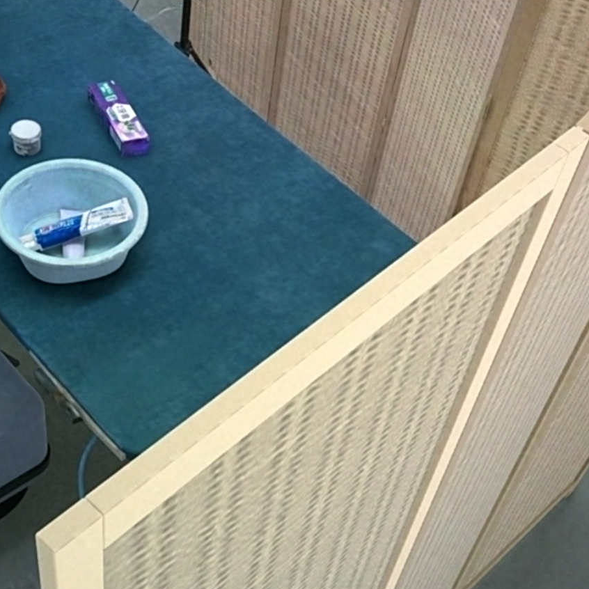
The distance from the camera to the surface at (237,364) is 1.75 metres.
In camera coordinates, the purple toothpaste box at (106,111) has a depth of 2.07 metres.
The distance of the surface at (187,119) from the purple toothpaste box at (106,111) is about 0.17 metres.
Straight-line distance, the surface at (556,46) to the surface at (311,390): 1.39 metres.
